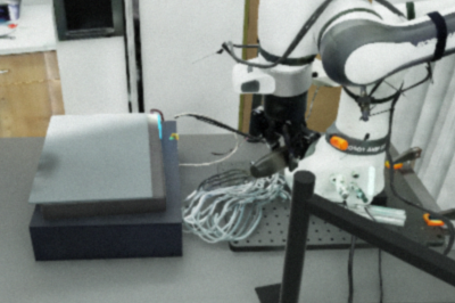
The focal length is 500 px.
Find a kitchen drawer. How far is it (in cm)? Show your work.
Location: (3, 65)
Edge pixels: (5, 54), (8, 84)
Size in pixels = √((8 - 5)² + (84 - 54)²) = 30 px
True size ≈ 14.3 cm
Distance = focal length · true size / size in pixels = 500 · 14.3 / 30 = 238.3 cm
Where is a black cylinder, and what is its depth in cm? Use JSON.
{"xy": [275, 163], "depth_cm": 90.0}
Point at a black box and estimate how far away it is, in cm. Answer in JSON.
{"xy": [94, 243], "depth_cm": 100.3}
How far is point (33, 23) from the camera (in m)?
2.54
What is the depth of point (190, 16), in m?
2.22
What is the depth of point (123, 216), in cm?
100.0
